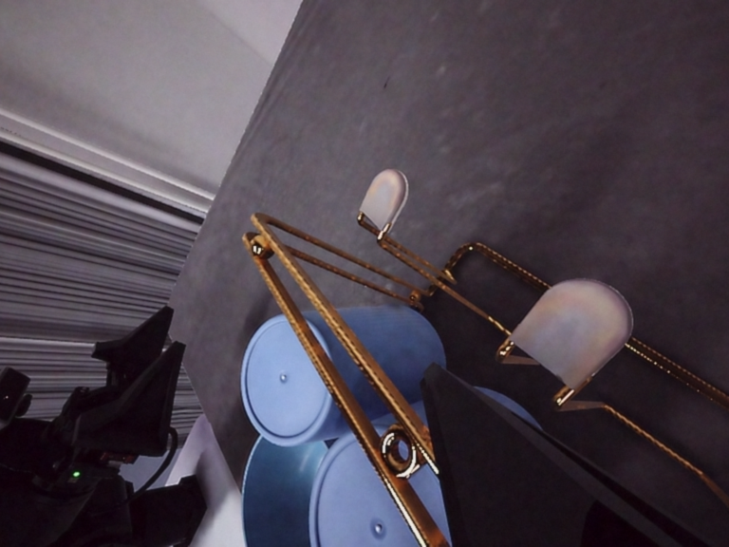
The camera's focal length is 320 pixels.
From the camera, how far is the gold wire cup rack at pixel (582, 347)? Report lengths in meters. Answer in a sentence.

The distance between the lens and the gold wire cup rack at pixel (582, 347) is 0.077 m.

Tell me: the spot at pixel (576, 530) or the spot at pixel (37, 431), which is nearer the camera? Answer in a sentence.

The nearer to the camera, of the spot at pixel (576, 530) and the spot at pixel (37, 431), is the spot at pixel (576, 530).

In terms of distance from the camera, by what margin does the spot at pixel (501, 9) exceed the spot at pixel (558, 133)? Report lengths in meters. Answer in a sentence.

Measured from the camera, the spot at pixel (501, 9) sits behind the spot at pixel (558, 133) by 0.064 m.

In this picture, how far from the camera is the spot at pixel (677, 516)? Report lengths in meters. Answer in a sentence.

The range from the camera to the spot at pixel (677, 516) is 0.153 m.

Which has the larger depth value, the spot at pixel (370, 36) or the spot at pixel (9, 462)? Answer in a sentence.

For the spot at pixel (370, 36) versus the spot at pixel (9, 462), the deeper object is the spot at pixel (370, 36).

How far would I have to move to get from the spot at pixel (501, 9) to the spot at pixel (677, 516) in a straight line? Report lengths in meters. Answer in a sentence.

The actual distance between the spot at pixel (501, 9) and the spot at pixel (677, 516) is close to 0.401 m.

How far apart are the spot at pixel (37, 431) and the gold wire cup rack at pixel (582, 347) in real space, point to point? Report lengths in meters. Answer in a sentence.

The 3D distance between the spot at pixel (37, 431) and the gold wire cup rack at pixel (582, 347) comes to 0.407 m.

